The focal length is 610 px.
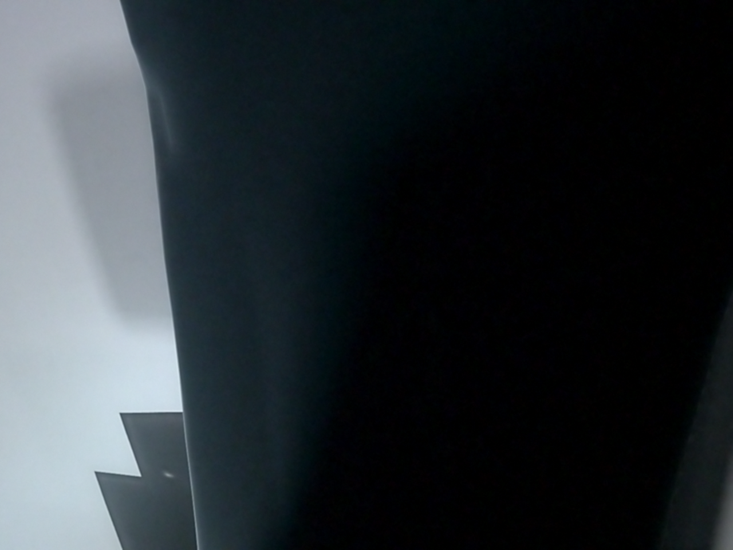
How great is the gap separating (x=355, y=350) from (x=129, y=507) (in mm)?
173

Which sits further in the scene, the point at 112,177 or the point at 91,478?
the point at 91,478

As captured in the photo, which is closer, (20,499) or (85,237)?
(85,237)

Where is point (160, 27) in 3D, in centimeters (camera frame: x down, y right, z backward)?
(-2.7, -2.3, -6.7)

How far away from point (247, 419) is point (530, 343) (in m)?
0.039

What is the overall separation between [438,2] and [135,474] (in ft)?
0.617

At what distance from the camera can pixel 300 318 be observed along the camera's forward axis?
6.8 cm

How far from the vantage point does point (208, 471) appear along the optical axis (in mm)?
89

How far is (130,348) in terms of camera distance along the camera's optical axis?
17.9cm

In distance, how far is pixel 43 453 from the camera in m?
0.216

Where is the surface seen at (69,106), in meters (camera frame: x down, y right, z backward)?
(-0.044, -0.079, -0.160)

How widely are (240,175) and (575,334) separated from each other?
0.039m

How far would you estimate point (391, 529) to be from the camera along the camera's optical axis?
0.235ft

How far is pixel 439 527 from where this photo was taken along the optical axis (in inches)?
2.74

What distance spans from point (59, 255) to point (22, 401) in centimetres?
6.6

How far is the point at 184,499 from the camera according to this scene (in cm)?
18.9

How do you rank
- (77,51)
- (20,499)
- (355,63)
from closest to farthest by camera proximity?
(355,63), (77,51), (20,499)

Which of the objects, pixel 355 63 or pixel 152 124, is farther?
pixel 152 124

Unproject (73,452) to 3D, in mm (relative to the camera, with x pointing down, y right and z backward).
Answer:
(61, -100, -208)

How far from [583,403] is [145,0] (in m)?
0.065

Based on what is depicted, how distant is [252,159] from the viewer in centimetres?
6.4

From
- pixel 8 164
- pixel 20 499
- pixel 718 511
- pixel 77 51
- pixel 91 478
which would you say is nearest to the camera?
pixel 718 511

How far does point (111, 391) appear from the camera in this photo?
0.189 metres
